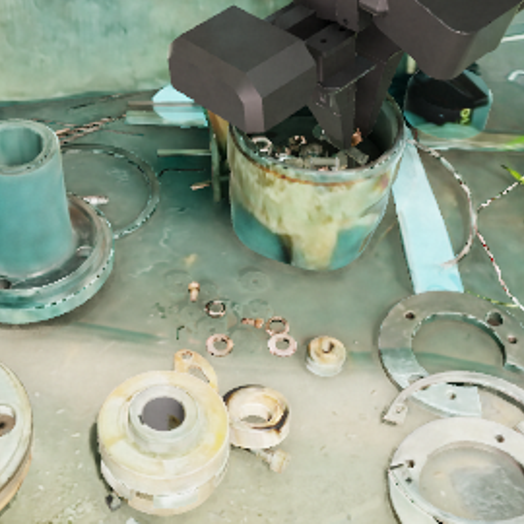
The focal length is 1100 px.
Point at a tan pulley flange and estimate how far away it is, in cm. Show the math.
Location: (167, 418)
Opposite edges: (163, 371), (163, 515)
Size in the image = 515 − 371 = 144 px
Actual size ≈ 6.4 cm
Depth = focal length × actual size ÷ size in the image = 1100 × 6.4 ÷ 144 = 48.9 cm
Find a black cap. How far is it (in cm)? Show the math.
Location: (464, 113)
Opposite edges: (403, 104), (491, 104)
Size in the image = 491 − 403 = 88 px
Actual size ≈ 5.4 cm
Depth = focal length × actual size ÷ size in the image = 1100 × 5.4 ÷ 88 = 67.5 cm
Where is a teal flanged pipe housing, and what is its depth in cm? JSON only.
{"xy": [45, 233], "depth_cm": 55.5}
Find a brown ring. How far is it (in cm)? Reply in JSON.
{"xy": [268, 402], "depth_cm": 52.4}
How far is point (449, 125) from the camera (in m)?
0.683
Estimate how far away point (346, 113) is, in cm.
54.7
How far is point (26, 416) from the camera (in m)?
0.473
